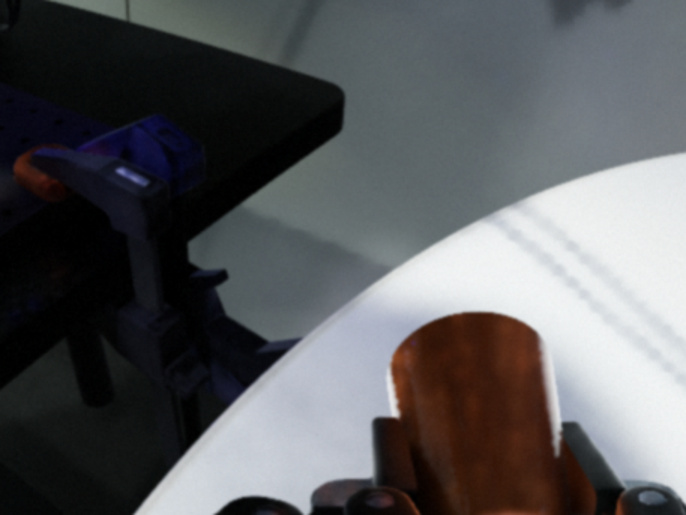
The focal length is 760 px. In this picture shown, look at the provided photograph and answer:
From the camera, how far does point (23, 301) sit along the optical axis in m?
0.32

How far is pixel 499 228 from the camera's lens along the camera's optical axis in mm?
306

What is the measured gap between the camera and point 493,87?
3.393ft

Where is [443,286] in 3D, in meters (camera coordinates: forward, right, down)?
(0.276, 0.037, 0.010)

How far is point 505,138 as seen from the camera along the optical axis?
41.83 inches

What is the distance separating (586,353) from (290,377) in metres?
0.10

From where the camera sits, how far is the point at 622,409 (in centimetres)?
23.0

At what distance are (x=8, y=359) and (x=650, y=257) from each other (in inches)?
10.90

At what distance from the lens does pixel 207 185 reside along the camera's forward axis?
1.291 feet

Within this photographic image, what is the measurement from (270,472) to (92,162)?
0.605 feet

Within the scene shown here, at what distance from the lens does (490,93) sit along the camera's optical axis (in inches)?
41.03

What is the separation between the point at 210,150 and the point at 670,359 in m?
0.28

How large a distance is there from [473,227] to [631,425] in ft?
0.37

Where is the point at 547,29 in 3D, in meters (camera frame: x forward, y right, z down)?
(0.937, 0.264, -0.302)

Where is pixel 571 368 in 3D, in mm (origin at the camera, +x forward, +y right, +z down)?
(244, 77, 37)

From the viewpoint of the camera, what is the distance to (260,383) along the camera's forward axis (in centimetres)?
23.4

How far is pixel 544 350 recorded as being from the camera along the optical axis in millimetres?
167

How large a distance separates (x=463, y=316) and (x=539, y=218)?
0.16 metres
